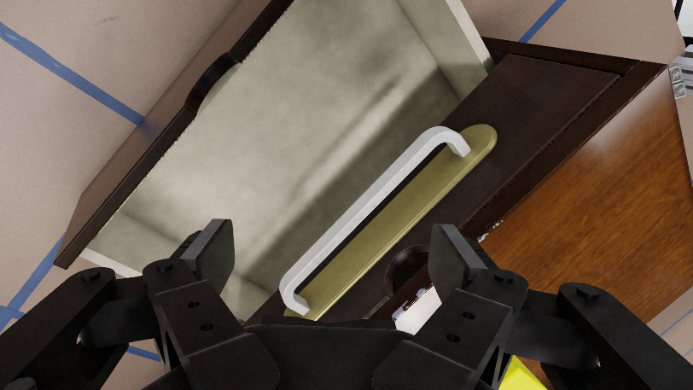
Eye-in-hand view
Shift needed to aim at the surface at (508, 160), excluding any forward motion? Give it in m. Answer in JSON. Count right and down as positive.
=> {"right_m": 0.108, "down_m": -0.012}
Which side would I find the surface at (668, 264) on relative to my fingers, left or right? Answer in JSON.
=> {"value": "right"}
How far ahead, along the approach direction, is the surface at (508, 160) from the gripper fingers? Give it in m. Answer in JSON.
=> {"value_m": 0.097}
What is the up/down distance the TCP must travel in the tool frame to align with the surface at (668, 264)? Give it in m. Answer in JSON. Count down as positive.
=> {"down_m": 0.083}
